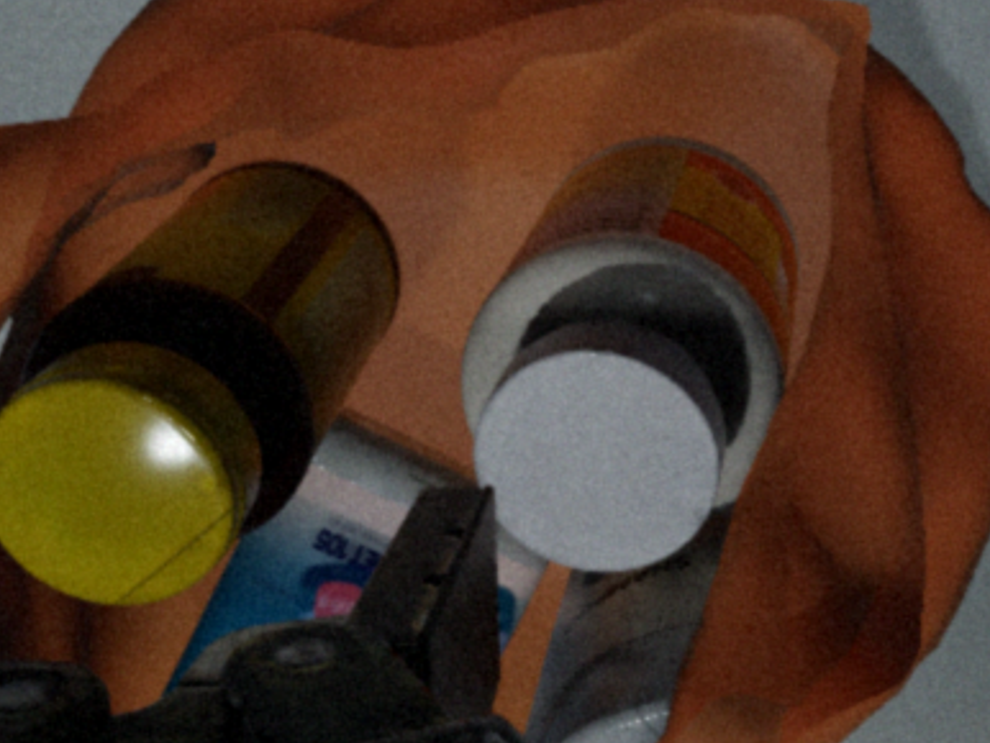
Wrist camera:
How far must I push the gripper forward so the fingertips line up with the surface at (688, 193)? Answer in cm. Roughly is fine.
About 13cm.
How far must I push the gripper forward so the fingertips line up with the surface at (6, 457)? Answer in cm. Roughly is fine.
About 7cm.
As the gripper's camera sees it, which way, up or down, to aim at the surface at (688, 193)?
Up.
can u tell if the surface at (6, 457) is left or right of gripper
Left.
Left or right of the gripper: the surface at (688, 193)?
Left.
